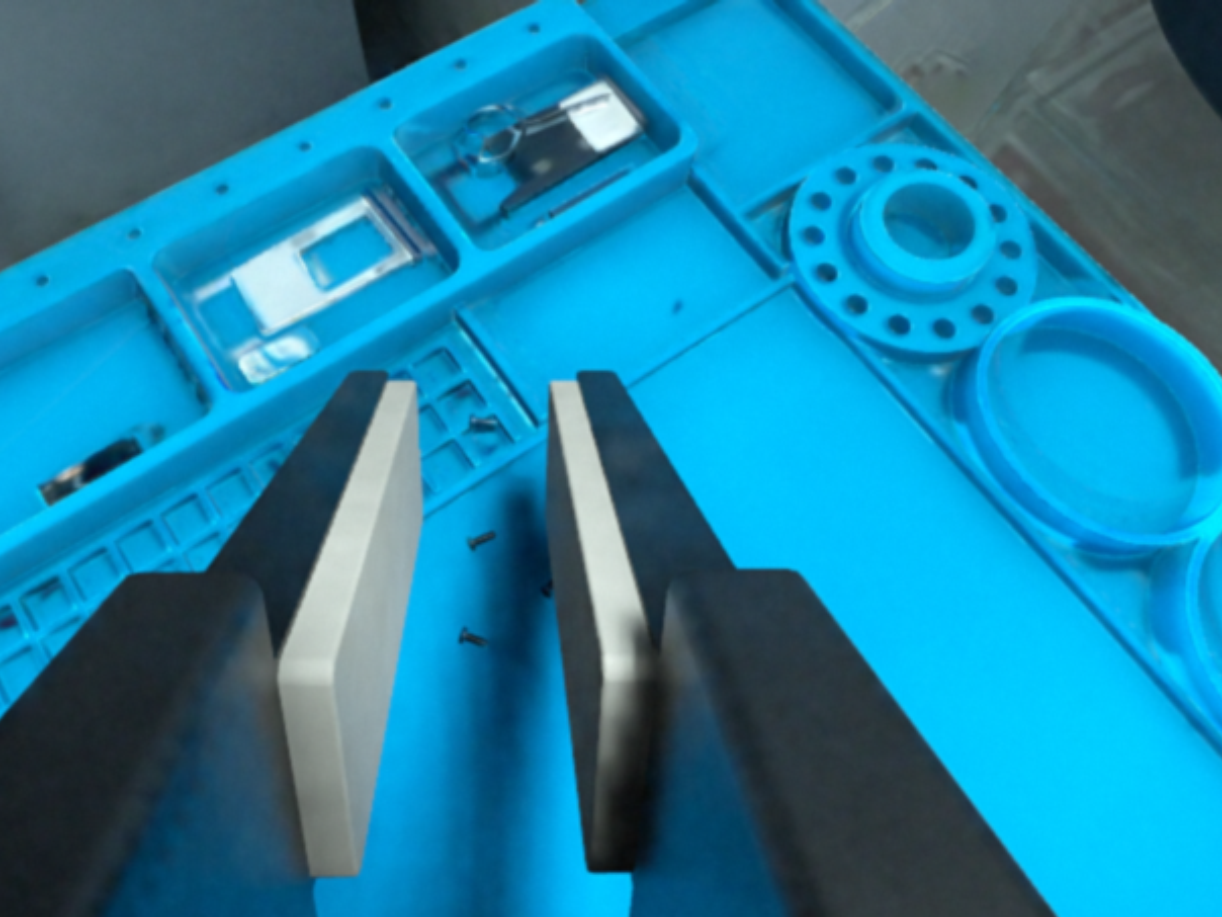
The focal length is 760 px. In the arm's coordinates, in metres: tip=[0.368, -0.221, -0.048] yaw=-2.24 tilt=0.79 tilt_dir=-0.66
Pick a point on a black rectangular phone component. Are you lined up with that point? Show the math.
Black rectangular phone component: pixel (553, 140)
Where the gripper would land if it went straight down: (488, 513)
Gap right in the image ~ 0.011 m
Gap up in the image ~ 0.066 m
Image right, in the arm's axes = (cos(yaw), sin(yaw)) = (cos(-2.24), sin(-2.24)) = (-0.620, -0.784)
Image up, in the arm's axes = (-sin(yaw), cos(yaw)) = (0.784, -0.620)
Move = gap right * image right + gap up * image up = 0.011 * (-0.620, -0.784) + 0.066 * (0.784, -0.620) = (0.045, -0.050) m
Goal = tip + move = (0.368, -0.221) + (0.045, -0.050) = (0.413, -0.271) m
Length of the move = sqrt(0.045**2 + (-0.050)**2) = 0.067 m
Lined up (within 0.02 m)? 0.067 >= 0.02, so no
